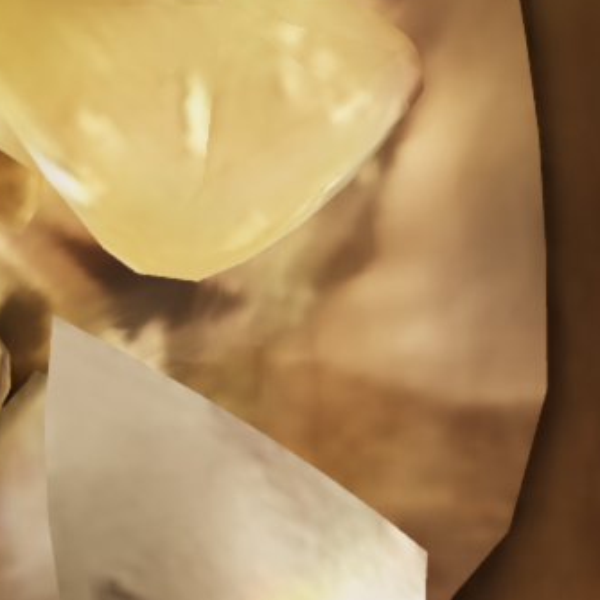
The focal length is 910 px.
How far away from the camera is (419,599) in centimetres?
14.9

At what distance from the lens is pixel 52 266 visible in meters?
0.35

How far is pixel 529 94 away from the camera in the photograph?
0.31 metres

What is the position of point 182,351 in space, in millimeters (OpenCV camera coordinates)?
(-48, 21, 368)

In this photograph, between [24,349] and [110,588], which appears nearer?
[110,588]

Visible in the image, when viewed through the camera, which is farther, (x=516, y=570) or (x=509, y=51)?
(x=516, y=570)

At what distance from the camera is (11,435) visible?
373 millimetres

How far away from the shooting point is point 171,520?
0.465ft

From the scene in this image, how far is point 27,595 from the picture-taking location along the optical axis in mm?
379

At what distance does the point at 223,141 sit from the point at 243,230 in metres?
0.03

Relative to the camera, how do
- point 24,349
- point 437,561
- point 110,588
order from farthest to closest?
point 437,561 > point 24,349 > point 110,588

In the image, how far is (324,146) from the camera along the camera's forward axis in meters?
0.29

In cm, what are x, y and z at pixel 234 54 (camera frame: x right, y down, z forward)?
(-2.1, -7.6, 28.6)

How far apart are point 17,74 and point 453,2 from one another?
0.455 feet

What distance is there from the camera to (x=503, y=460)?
35.6cm

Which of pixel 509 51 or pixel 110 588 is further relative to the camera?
pixel 509 51

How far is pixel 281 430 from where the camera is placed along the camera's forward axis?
0.38 m

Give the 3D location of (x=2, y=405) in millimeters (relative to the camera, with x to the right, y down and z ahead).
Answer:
(-130, 46, 389)

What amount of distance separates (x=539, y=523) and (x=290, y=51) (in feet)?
0.67

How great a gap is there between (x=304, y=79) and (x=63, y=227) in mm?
118

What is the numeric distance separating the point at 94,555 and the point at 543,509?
248mm

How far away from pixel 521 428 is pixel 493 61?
0.13 metres

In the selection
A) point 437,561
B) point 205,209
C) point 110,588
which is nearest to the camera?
point 110,588
